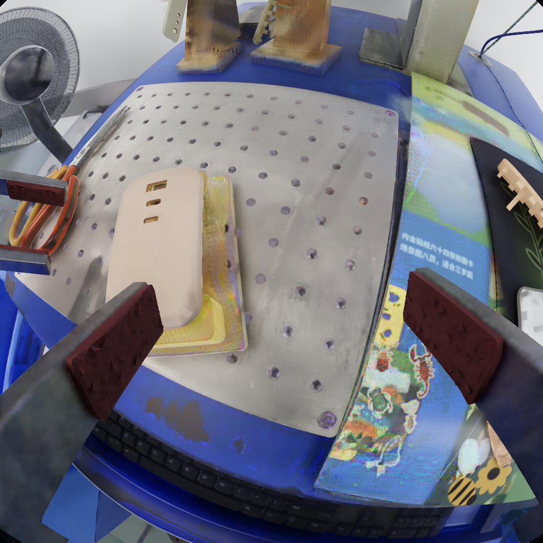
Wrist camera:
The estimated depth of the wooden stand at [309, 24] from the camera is 0.206 metres.
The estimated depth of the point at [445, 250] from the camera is 0.147 metres.
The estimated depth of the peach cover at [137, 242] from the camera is 0.119 metres.
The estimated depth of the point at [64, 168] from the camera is 0.191 metres.
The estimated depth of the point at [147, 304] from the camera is 0.068 metres.
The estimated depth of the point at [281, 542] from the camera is 0.153 metres.
